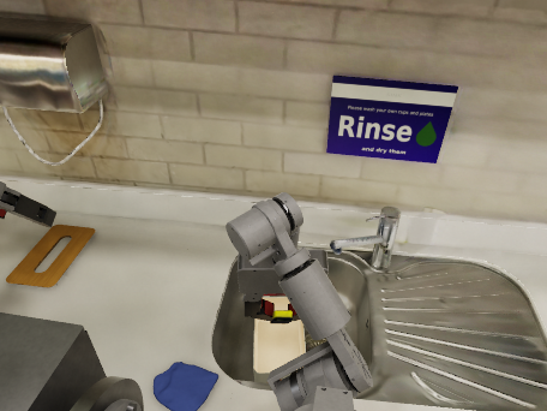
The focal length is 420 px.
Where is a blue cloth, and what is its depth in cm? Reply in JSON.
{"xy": [194, 385], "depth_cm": 83.9}
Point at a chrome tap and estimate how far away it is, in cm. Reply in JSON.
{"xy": [380, 254], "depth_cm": 112.5}
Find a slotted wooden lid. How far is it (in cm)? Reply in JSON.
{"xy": [56, 270], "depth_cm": 105.7}
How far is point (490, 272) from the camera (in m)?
1.183
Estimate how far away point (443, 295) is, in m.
1.105
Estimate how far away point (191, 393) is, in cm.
82.5
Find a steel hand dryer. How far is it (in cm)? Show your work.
Location: (70, 69)
Edges: (49, 110), (56, 21)
Apparent size = √((56 − 49)² + (110 − 21)²) = 89 px
Real size ≈ 19.1 cm
Distance = focal length × real size / apparent size = 420 × 19.1 / 89 = 90.1 cm
